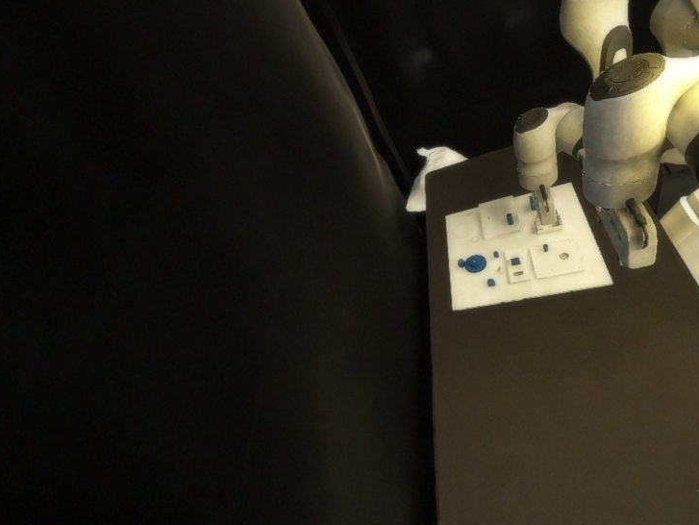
Estimate the distance from the camera to point (x=642, y=274).
Answer: 82.3 centimeters
Say the depth of the white task board @ (x=570, y=234).
Answer: 97.3 centimeters
Estimate the distance from the camera to point (x=660, y=409).
Answer: 65.4 centimeters
dist point (x=494, y=202) to the white task board @ (x=570, y=234)?
Answer: 25.7 centimeters
From the camera's point of view, which is nearer: point (x=632, y=434) or point (x=681, y=206)?
Answer: point (x=632, y=434)
Which has the larger depth value, point (x=494, y=202) or point (x=491, y=362)?
Answer: point (x=494, y=202)
